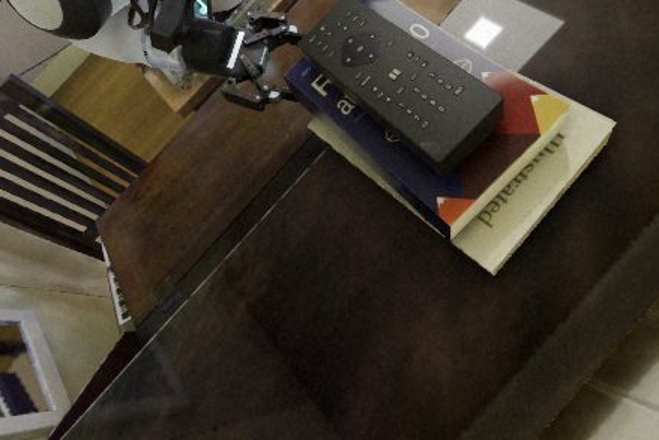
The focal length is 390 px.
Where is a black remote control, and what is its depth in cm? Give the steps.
Position in the image: (350, 54)
Opposite edges: (370, 115), (429, 46)
Span in pixels = √((429 - 370)² + (115 - 46)²) = 91 px
Actual span ≈ 5.9 cm
Distance from the camera = focal length × actual span / span in pixels = 390 × 5.9 / 91 = 25.3 cm
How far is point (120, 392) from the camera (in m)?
0.350
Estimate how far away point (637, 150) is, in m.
0.272
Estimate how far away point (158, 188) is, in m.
0.828
